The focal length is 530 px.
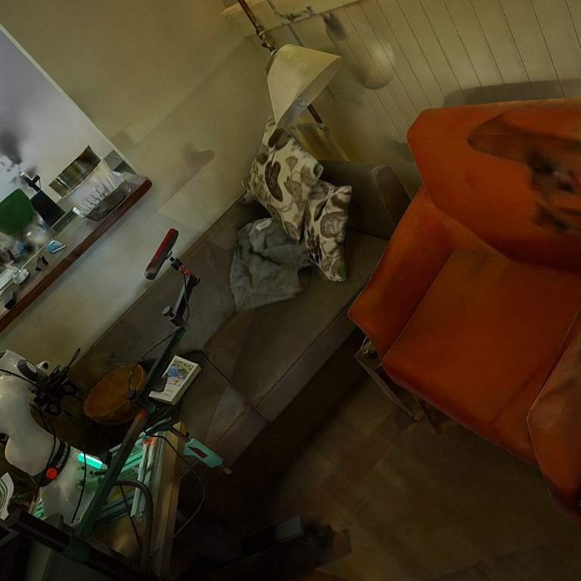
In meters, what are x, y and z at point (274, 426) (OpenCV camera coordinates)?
(-0.058, 0.505, 1.971)

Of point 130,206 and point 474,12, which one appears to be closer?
point 474,12

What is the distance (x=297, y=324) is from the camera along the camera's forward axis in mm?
2014

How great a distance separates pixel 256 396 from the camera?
189.8 centimetres

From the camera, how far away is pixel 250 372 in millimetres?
2003

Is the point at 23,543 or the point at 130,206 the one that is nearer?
the point at 23,543

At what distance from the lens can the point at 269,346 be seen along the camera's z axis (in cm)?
203.0

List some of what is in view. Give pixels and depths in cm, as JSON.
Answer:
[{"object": "green bowl", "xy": [19, 212], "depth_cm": 273.1}, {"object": "floral pillow", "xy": [286, 191], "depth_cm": 213.7}, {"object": "book", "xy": [180, 370], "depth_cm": 218.0}, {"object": "shiny metal container", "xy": [84, 160], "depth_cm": 214.2}]

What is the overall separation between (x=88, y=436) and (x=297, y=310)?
40.96 inches

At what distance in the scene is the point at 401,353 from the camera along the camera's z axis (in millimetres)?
1600

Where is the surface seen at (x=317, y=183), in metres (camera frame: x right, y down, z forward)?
(0.106, -0.423, 2.094)

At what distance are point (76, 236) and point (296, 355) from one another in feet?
3.706

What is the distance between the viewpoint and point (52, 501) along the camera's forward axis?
4.567 ft

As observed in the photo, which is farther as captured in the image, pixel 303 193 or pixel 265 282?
pixel 265 282

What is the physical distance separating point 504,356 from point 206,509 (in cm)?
119.7

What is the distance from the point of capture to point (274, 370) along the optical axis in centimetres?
192.6

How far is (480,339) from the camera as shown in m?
1.458

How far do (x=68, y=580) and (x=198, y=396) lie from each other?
992 millimetres
